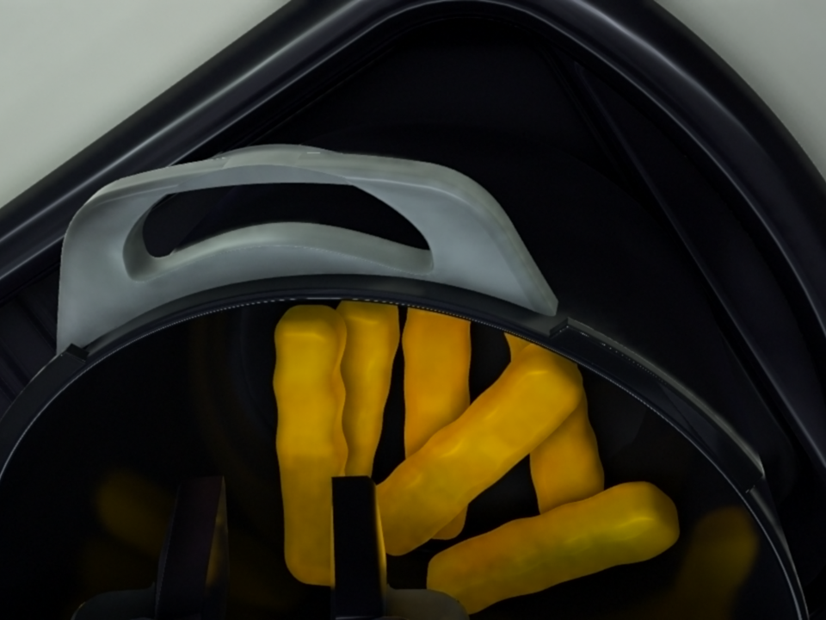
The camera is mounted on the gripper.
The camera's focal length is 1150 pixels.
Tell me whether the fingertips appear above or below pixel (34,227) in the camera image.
In the camera image, the fingertips are below pixel (34,227).
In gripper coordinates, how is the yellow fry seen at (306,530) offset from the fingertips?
The move is 0.003 meters to the right, 0.015 meters down and 0.020 meters forward.
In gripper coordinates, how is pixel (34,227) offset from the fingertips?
The move is 0.045 meters to the left, 0.039 meters up and 0.035 meters forward.
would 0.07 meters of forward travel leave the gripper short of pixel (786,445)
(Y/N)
N
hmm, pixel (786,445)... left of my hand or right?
Pretty sure it's right.
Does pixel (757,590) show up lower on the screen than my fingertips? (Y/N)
Y.
